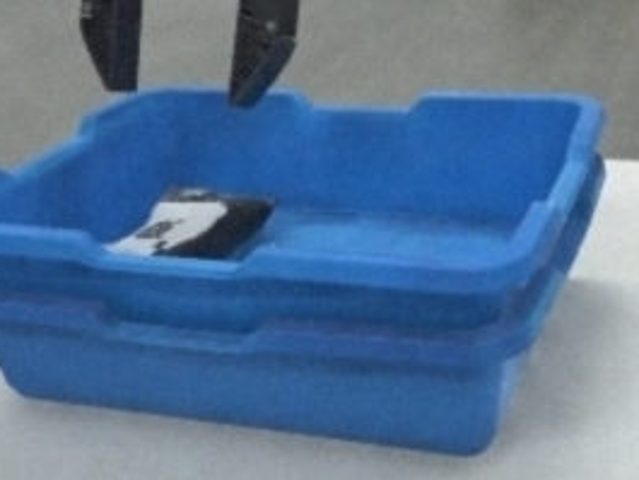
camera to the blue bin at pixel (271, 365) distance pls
I'd say 463 mm.
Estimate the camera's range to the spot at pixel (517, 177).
594 mm or so.
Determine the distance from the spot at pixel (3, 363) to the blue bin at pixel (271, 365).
approx 166 mm
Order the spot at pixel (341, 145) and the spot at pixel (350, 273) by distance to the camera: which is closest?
Looks like the spot at pixel (350, 273).
